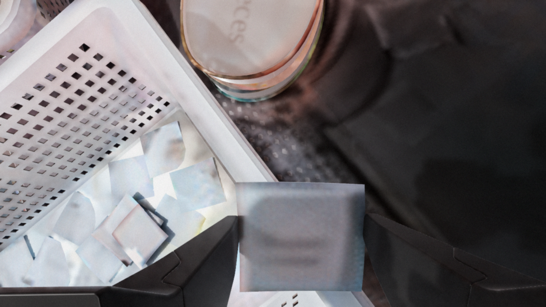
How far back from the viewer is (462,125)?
0.25 metres

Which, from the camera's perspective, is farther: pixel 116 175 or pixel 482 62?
pixel 116 175

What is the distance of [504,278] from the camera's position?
5.7 cm

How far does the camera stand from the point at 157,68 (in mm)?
181

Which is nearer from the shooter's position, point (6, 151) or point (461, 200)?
point (461, 200)

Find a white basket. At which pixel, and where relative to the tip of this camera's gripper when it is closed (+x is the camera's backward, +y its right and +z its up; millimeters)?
(124, 32), offset (-112, -127, 125)

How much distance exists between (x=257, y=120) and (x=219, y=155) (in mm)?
132

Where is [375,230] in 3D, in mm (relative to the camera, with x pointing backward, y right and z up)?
(-94, 35, -26)

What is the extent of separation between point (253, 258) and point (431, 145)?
21.8cm

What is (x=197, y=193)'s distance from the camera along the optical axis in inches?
11.36

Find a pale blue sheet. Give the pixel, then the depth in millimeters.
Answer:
(199, 188), 289 millimeters

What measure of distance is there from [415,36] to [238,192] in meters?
0.26

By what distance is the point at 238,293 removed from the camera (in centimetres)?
26.7

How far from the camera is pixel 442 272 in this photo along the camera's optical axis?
6.4cm

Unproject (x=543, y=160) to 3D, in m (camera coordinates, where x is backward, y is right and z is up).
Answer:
(-0.237, 0.230, -0.006)

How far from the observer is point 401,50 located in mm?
273

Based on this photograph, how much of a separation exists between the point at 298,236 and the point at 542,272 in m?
0.25

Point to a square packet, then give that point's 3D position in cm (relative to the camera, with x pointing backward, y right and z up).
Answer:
(272, 239), at (-10.6, 0.0, -3.3)

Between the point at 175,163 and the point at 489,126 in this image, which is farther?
the point at 175,163

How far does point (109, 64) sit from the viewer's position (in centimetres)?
33.9
